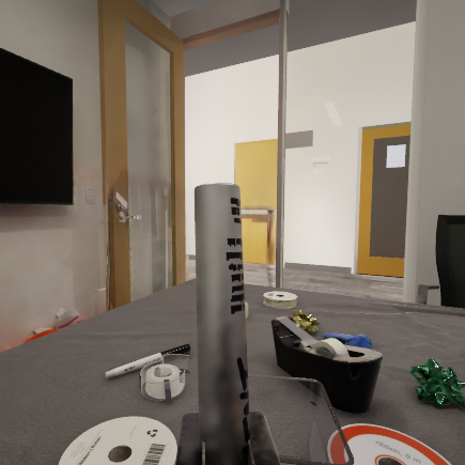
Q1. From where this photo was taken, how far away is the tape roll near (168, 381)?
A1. 388 mm

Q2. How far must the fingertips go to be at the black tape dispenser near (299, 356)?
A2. 357 mm

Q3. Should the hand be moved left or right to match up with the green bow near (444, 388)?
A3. Right

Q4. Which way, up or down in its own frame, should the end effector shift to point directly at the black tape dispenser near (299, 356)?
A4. Down

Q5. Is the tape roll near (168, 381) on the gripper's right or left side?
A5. Left

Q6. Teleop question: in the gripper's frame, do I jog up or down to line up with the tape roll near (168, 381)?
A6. Down

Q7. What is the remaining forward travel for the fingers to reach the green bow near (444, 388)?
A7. 283 mm

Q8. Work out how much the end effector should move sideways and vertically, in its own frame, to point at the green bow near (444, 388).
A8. 279 mm right, 111 mm down

